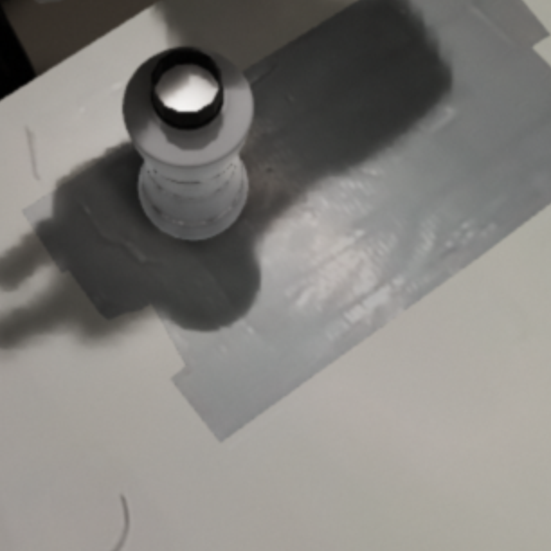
[INFO] range to the white bottle at (186, 144): 55.7 cm
[INFO] range to pixel (216, 148): 56.0 cm
[INFO] pixel (454, 101) → the white bottle at (186, 144) length: 24.8 cm
[INFO] pixel (216, 148) to pixel (202, 285) dist: 15.7 cm
[INFO] pixel (202, 285) camera range: 70.1 cm
[INFO] distance camera to pixel (361, 80): 73.8 cm
[INFO] estimated depth of pixel (456, 153): 72.9 cm
[INFO] pixel (454, 101) depth: 73.8 cm
